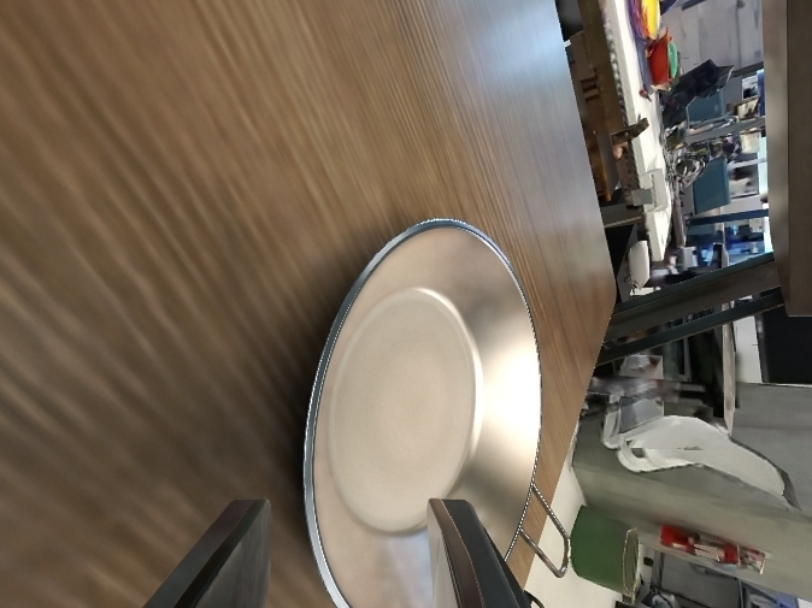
1. The spot at pixel x=133, y=114: how far above or below the gripper axis, as the wrist camera sees it? A rough figure will do. Reply in plain English.
3 in up relative to the gripper axis.
2. In the image from the wrist camera, what shift lines the gripper up on the metal pan @ x=429, y=382? A rough figure will do. Reply in plain English.
Shift 1 in to the right and 1 in up.
3. Work out how far the gripper fingertips are from the spot at pixel x=434, y=122. A rough figure will do. Reply in plain English.
Distance is 6 in.
4. Checking alignment with the spot at pixel x=599, y=361: does the arm go left or right? Reply in plain English.
I'm going with right.
5. Along the tool's pointing axis, how far past the tip is the metal pan @ x=429, y=382? A rough figure will do. Reply in plain English.
Roughly 4 in ahead of the tips.
6. State the lateral offset of the spot at pixel x=133, y=114 with respect to the gripper tips. A rough figure will do. Reply in plain English.
About 2 in to the left.
